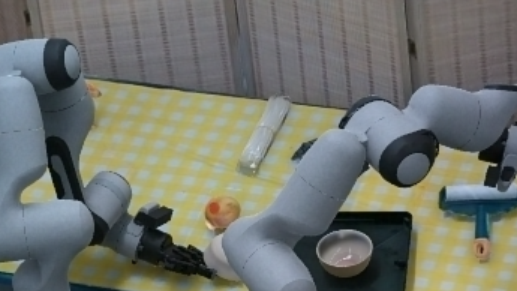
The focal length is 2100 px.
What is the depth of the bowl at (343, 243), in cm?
442.9
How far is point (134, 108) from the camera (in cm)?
494.1
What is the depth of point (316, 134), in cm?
479.6
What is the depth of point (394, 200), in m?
4.598
